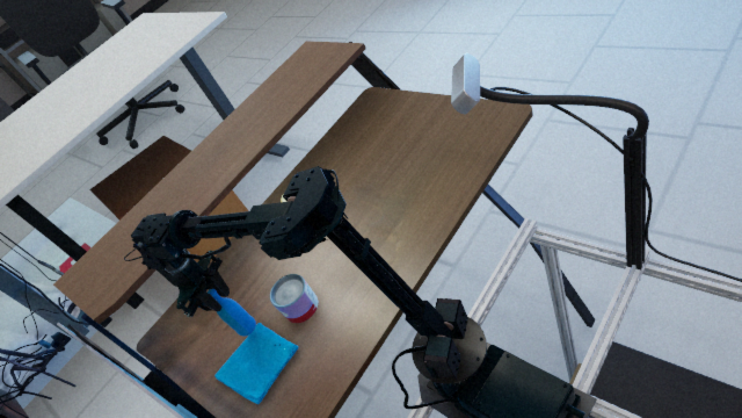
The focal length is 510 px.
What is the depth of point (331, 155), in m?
1.16
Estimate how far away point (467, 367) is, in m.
0.66
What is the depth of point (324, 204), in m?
0.52
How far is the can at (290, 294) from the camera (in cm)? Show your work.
True size ~ 8.4 cm
Edges: (277, 281), (312, 315)
Apparent size = sqrt((312 - 277)**2 + (315 - 281)**2) = 49 px
Depth = focal length * true size / apparent size = 510 * 8.4 / 49 = 87.4 cm
